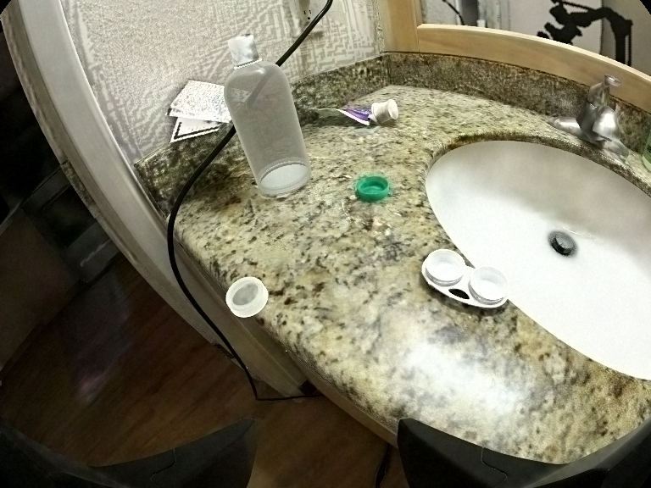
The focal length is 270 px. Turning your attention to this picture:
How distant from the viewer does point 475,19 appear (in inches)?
13.12

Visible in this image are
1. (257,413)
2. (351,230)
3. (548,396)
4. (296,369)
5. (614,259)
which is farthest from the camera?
(257,413)

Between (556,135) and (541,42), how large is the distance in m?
0.173

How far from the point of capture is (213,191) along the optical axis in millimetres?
328

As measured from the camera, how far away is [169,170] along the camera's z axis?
293mm

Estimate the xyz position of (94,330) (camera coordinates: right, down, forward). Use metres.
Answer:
(-1.505, 0.566, 1.279)

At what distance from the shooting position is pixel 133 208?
0.283 m

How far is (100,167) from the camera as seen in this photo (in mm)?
231

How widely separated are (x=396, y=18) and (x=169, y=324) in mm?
1548

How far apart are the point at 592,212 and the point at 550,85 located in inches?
9.23

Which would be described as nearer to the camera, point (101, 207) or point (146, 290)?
point (101, 207)

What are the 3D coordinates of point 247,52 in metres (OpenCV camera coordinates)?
(-0.068, -0.169, 0.194)

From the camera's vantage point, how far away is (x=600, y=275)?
272 mm

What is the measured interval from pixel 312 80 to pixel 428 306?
397 mm

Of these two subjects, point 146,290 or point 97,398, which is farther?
point 146,290

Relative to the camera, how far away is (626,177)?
0.220m

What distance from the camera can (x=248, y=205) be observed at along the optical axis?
11.26 inches
